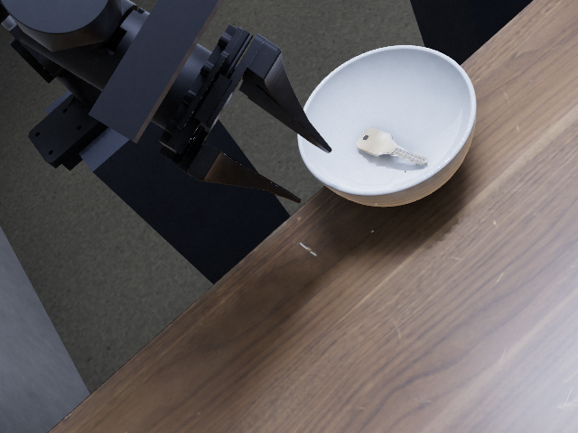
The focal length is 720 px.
> Say the depth of the key at 382,140.
Roughly 60 cm.
> Distance of the surface at 176,312 relative to the key at 382,140?
Roughly 120 cm.
> I need to know: is the surface at 128,208 over 110 cm from the camera?
Yes.
